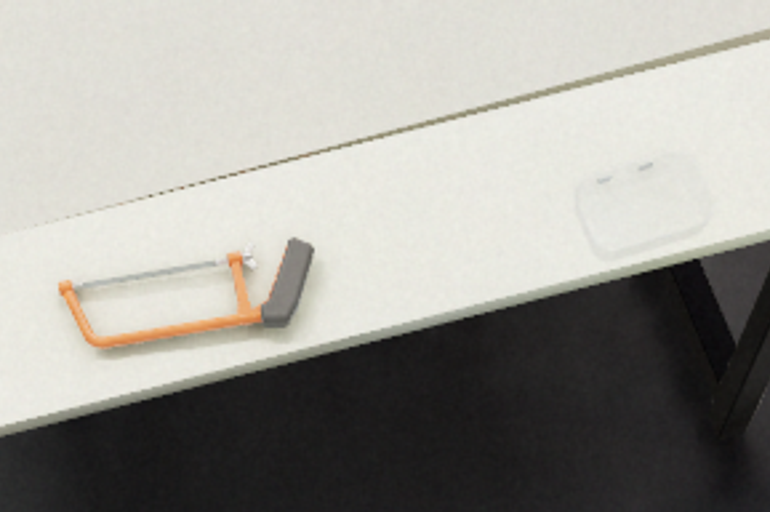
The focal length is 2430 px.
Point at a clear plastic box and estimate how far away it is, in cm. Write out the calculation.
Location: (632, 220)
Opposite edges: (580, 224), (708, 184)
Apparent size = sqrt((708 - 580)^2 + (224 - 184)^2) = 134 px
Physical size: about 13.0 cm
Depth = focal length * physical size / apparent size = 2430 * 13.0 / 134 = 235.7 cm
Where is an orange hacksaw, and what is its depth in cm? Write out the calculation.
Location: (278, 313)
Opposite edges: (69, 310), (305, 280)
Apparent size = sqrt((305 - 69)^2 + (310 - 280)^2) = 238 px
Physical size: about 23.0 cm
Depth = focal length * physical size / apparent size = 2430 * 23.0 / 238 = 234.8 cm
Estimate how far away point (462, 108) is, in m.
2.43
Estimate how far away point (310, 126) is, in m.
2.43
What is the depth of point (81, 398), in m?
2.33
